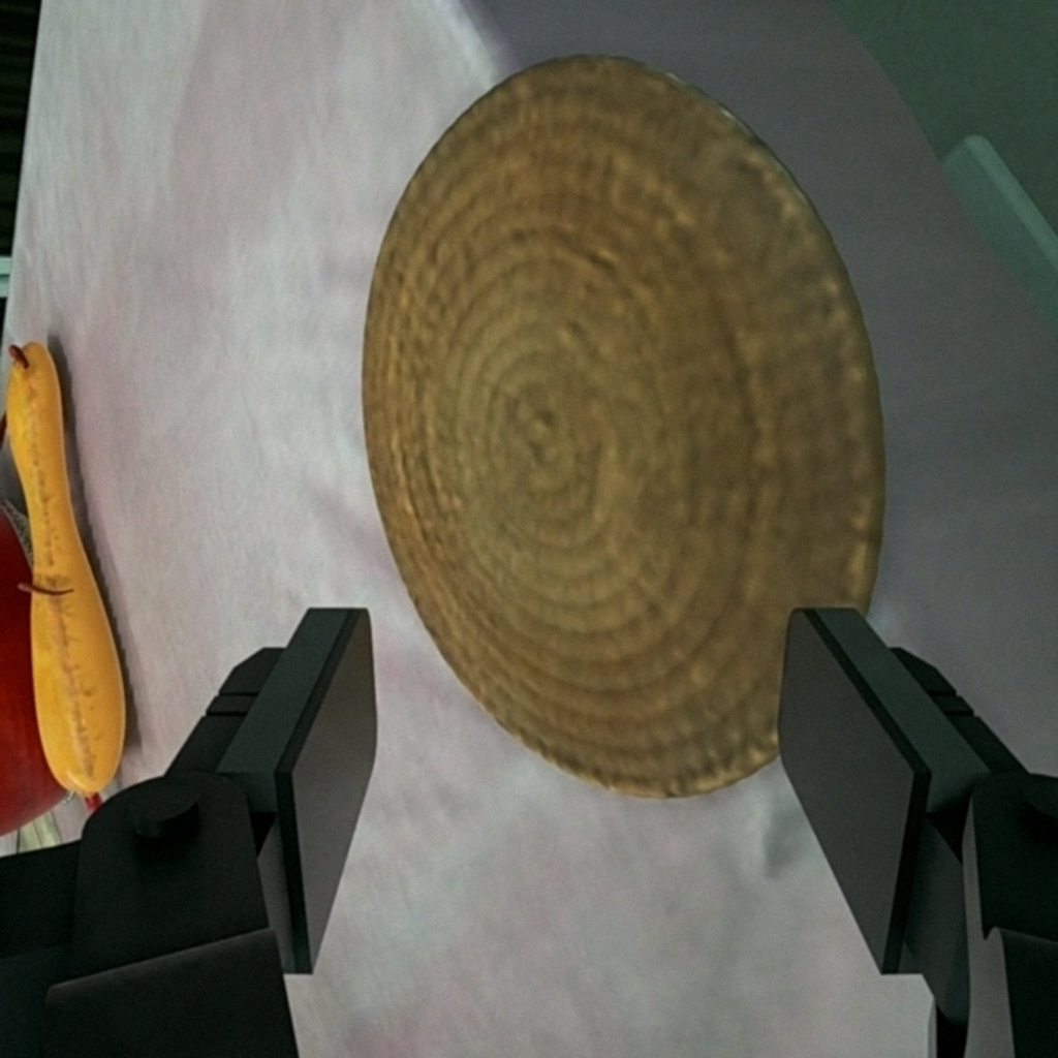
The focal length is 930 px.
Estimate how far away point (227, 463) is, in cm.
35.4
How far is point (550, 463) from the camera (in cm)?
20.4
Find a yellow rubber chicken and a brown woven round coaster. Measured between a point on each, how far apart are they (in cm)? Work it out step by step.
Yellow rubber chicken: pixel (96, 709), depth ≈ 49.2 cm
Brown woven round coaster: pixel (591, 437), depth ≈ 19.2 cm
Gap across the image ≈ 26.6 cm
Depth gap = 49.2 − 19.2 = 30.0 cm
Total distance = √(gap across the image² + depth gap²) = √(26.6² + 30.0²) = 40.1 cm
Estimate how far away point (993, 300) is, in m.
0.259
